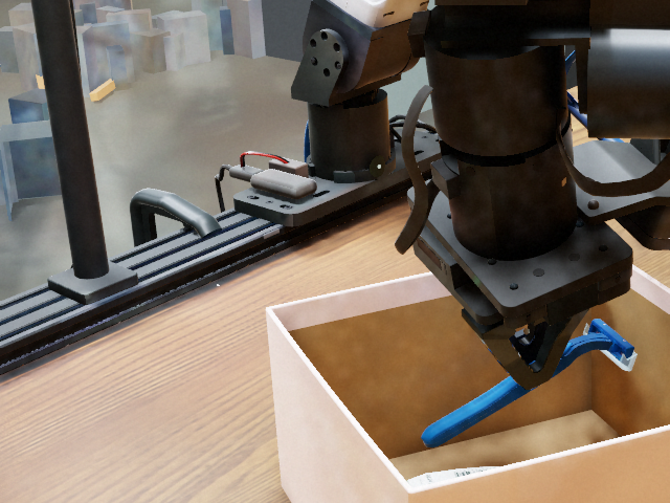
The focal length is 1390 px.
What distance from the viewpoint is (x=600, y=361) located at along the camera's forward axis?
0.750 meters

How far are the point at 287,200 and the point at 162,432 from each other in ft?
0.950

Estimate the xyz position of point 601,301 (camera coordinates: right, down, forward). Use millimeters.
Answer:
(119, 22, 621)

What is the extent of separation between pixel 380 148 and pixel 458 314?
0.358 metres

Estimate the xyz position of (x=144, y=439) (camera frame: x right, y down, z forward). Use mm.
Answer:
(-107, 105, 777)

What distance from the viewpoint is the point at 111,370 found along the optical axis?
33.82 inches

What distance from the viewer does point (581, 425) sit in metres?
0.755

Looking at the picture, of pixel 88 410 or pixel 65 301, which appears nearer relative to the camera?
pixel 88 410

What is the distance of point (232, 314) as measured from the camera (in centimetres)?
92.3

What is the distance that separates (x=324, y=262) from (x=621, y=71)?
476 millimetres

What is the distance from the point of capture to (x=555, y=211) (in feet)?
1.976

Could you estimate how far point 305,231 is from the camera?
3.400 ft

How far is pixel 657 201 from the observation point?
62.3 cm

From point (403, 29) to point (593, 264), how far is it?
441 millimetres

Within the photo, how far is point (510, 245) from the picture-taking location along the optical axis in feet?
1.994

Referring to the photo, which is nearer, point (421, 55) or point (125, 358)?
point (421, 55)

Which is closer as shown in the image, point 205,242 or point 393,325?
point 393,325
